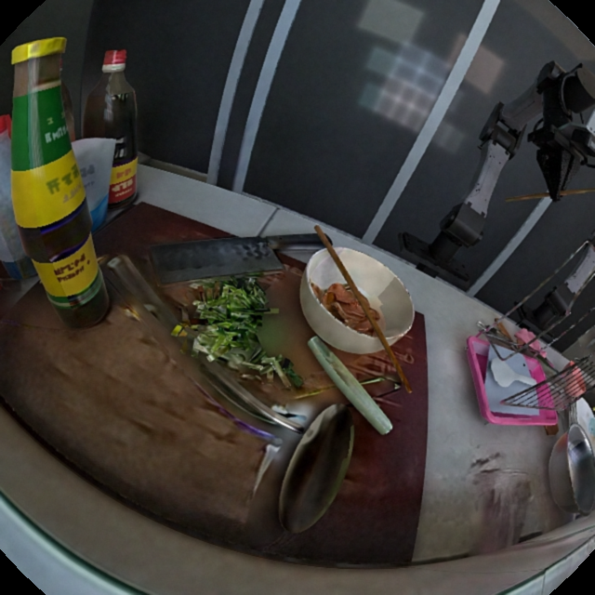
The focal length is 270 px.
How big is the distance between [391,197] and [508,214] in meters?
0.660

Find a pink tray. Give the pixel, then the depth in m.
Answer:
(478, 367), 0.332 m

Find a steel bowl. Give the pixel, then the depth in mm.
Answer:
[562,442], 268 mm

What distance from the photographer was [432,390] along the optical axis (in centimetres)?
33.2

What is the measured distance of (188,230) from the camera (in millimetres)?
374

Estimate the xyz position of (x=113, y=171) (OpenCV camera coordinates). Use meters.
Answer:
(-0.287, -0.197, 0.319)

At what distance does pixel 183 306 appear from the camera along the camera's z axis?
0.941 ft

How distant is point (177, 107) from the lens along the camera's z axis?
42.34 inches

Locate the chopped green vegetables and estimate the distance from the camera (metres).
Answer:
(240, 303), 0.300 metres

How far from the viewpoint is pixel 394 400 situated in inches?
11.40

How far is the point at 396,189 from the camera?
1.159 meters

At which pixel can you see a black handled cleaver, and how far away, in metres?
(167,258), 0.322 metres

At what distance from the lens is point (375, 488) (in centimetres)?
21.1

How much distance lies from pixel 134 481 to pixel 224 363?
147 millimetres

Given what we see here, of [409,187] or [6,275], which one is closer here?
[6,275]

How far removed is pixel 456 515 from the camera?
0.209 m

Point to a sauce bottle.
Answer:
(62, 201)

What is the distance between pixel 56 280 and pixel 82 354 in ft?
0.274

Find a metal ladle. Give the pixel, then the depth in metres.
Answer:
[313, 456], 0.220 metres

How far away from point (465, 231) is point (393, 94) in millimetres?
831

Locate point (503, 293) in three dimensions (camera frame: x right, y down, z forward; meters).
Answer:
(1.322, -0.027, 1.371)

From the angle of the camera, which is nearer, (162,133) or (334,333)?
(334,333)

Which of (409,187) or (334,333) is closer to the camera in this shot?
(334,333)
